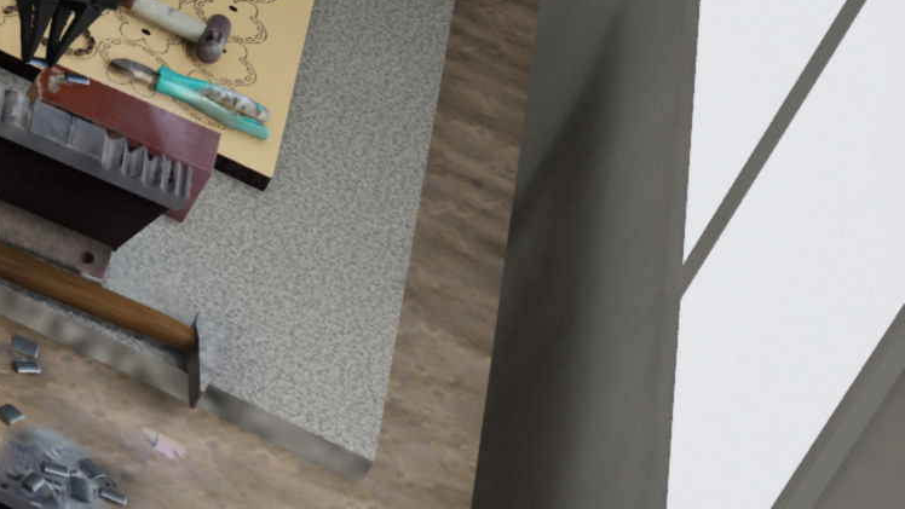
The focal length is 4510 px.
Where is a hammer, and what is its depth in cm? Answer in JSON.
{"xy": [101, 306], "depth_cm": 410.7}
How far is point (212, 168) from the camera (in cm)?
430.3
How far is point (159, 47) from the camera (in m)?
4.551
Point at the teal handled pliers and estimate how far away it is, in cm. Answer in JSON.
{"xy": [184, 88], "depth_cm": 447.1}
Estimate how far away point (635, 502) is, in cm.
413.2
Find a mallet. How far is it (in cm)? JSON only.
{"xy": [165, 16], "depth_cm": 456.9}
